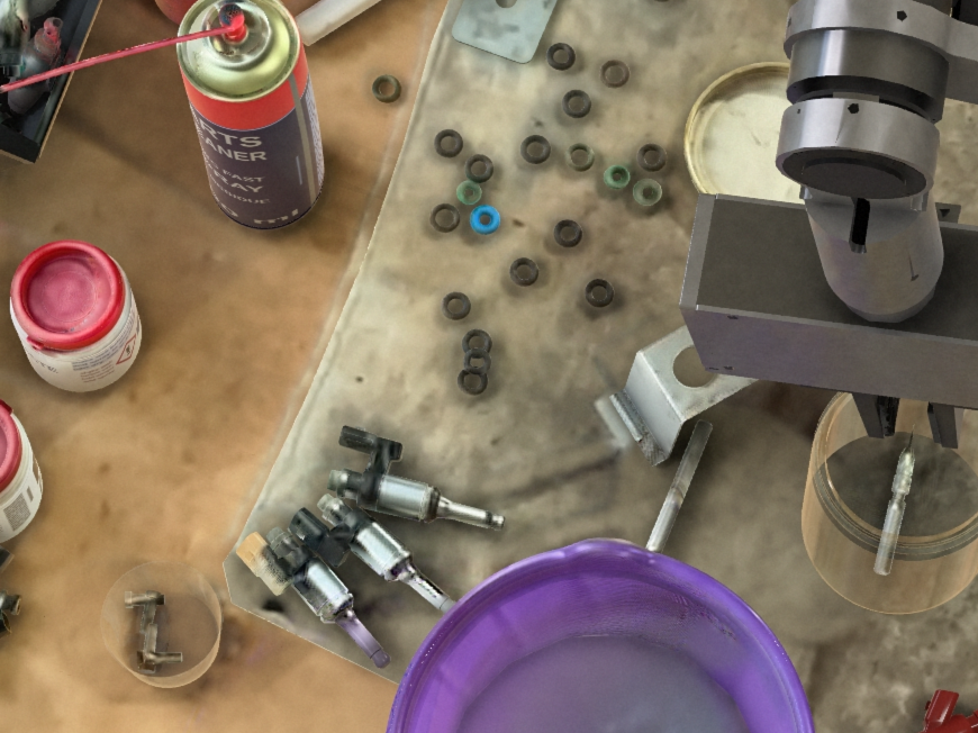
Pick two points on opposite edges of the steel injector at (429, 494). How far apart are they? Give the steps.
True span ≈ 6.8 cm
Edge pixels: (365, 468), (504, 525)
Span in pixels = √((504 - 365)² + (525 - 468)²) = 150 px
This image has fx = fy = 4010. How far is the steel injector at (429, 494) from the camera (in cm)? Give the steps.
Depth = focal length · true span / span in pixels = 4010 · 6.8 / 150 = 181.8 cm
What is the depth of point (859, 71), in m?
1.260
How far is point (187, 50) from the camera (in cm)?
171.3
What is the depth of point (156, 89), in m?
1.876
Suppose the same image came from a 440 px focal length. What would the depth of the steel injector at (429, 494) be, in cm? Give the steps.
Depth = focal length · true span / span in pixels = 440 · 6.8 / 150 = 19.9 cm
